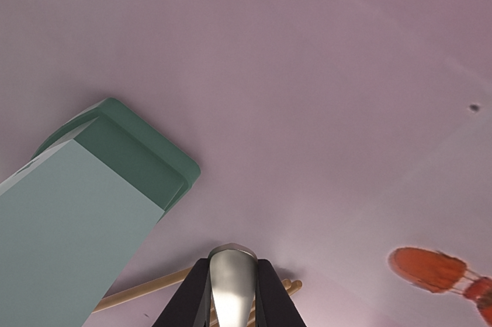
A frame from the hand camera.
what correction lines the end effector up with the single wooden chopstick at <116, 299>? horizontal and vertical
8.0 centimetres left, 13.2 centimetres down
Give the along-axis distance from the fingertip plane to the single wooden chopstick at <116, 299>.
about 10.7 centimetres
